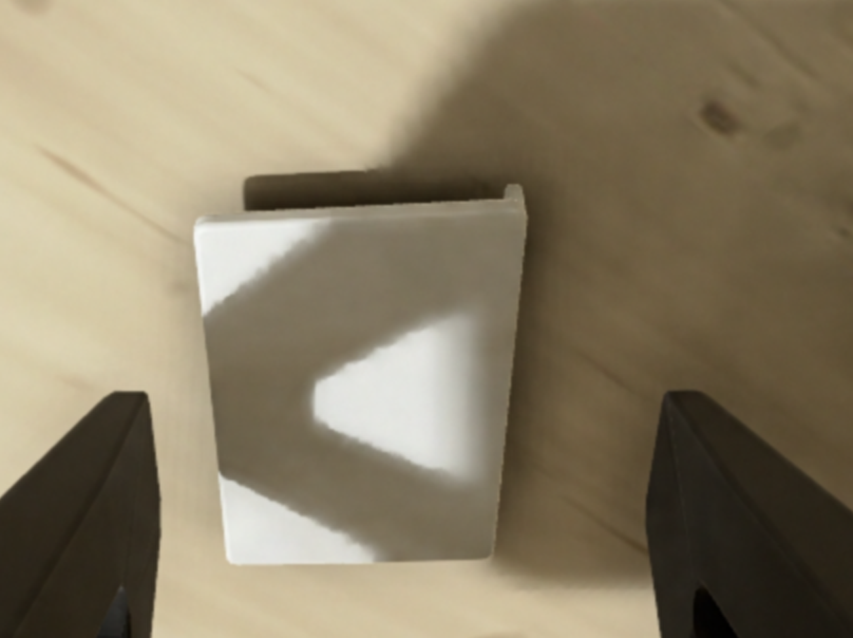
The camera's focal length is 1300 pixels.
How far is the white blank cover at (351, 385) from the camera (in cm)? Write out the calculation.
Actual span: about 2.5 cm
Endpoints: (211, 399), (510, 370)
Span in pixels = sqrt((510 - 211)^2 + (399 - 370)^2) = 300 px
Depth = focal length * actual span / span in pixels = 1300 * 2.5 / 300 = 10.8 cm
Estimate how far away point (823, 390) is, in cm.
11.8
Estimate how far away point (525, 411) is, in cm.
11.9
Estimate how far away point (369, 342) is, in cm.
10.4
